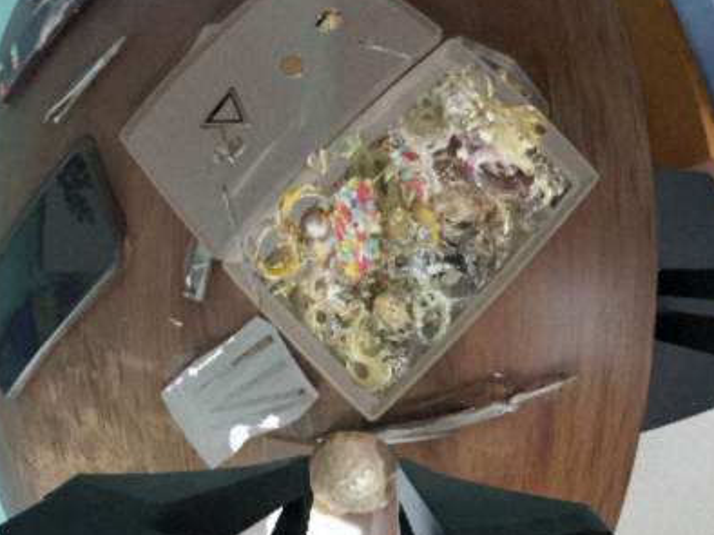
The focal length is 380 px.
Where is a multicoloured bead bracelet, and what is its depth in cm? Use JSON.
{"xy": [352, 265], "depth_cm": 13.1}
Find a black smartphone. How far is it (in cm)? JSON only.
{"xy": [37, 289], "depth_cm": 15.4}
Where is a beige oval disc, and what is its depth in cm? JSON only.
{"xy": [343, 465], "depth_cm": 9.8}
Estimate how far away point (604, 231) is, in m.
0.159
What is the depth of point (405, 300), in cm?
14.6
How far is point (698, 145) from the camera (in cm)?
65.3
